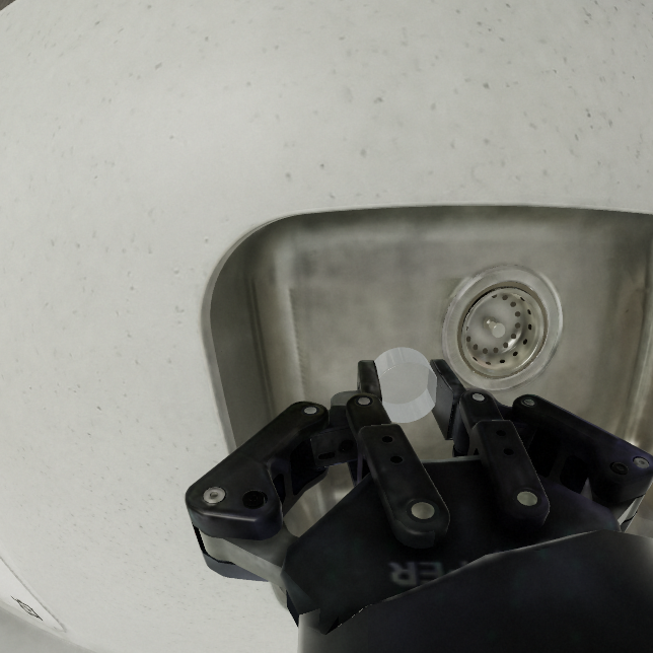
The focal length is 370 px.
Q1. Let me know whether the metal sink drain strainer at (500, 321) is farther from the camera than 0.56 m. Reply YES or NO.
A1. NO

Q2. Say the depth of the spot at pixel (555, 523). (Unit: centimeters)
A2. I'd say 6.6 cm.

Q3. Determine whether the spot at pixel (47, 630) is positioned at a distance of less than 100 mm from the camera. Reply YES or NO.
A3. NO

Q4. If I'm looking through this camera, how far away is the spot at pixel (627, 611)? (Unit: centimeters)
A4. Around 2.3 cm.

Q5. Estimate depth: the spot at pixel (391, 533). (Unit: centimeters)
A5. I'd say 7.0 cm.

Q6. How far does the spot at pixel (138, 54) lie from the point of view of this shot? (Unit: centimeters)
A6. 10.7 cm from the camera.

